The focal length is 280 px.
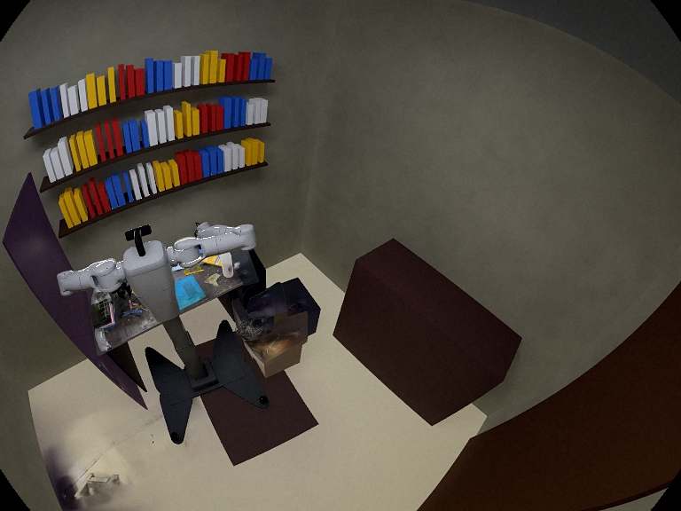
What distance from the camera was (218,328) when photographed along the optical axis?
2.17 meters

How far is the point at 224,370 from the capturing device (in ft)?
6.26

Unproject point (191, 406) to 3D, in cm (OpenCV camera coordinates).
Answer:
(-110.5, 111.8, 162.8)

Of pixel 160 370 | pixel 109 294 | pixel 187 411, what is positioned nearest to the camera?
pixel 109 294

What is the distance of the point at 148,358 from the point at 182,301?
2.877 feet

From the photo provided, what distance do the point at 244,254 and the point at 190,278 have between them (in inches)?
16.58

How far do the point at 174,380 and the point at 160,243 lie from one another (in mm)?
1326

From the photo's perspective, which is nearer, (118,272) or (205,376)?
(118,272)

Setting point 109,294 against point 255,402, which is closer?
point 109,294

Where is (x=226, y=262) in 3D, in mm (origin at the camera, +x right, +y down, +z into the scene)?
(-706, 41, 1616)

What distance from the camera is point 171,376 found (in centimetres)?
174.1

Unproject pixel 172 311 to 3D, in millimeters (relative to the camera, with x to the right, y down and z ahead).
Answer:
(-834, 280, 1182)

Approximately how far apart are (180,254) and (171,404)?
133.7cm

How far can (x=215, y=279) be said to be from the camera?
1.67 metres

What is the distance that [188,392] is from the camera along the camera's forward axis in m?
1.69

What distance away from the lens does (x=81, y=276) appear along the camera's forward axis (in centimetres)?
84.6

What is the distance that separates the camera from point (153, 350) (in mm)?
1850

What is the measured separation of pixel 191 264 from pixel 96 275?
458mm

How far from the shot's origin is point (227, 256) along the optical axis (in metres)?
1.60

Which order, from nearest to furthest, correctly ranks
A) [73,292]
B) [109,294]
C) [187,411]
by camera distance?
[73,292], [109,294], [187,411]

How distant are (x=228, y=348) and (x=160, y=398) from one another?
0.72m

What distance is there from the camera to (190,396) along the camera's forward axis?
1676 millimetres

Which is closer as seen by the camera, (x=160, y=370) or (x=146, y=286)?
(x=146, y=286)
